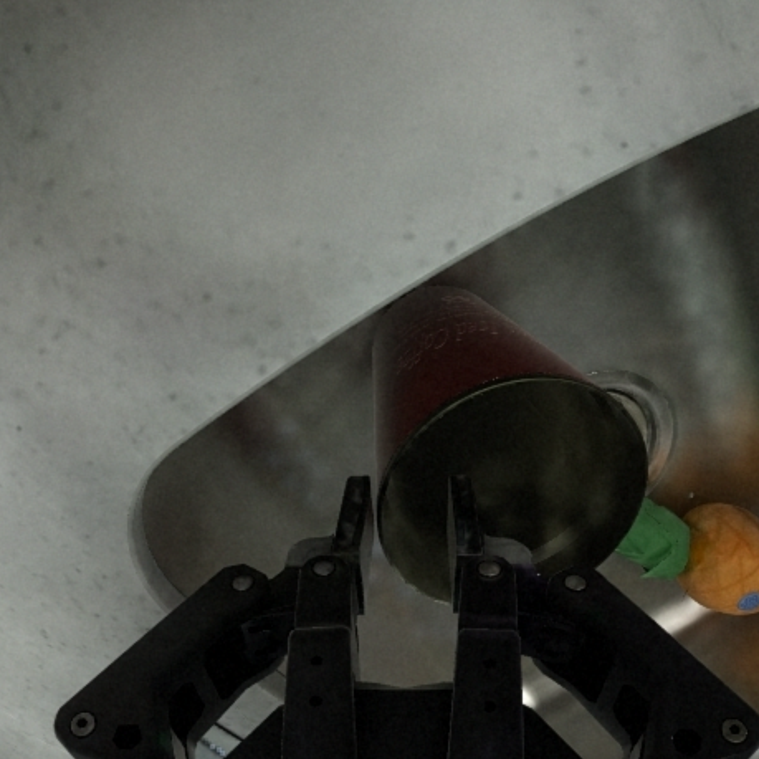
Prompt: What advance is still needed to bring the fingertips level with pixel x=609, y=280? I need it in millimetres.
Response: 148 millimetres

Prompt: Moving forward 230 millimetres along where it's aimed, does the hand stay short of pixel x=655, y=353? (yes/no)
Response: no

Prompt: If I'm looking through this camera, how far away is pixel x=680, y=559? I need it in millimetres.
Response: 327 millimetres

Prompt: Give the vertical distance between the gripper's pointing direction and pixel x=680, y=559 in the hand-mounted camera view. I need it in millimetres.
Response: down 132 millimetres

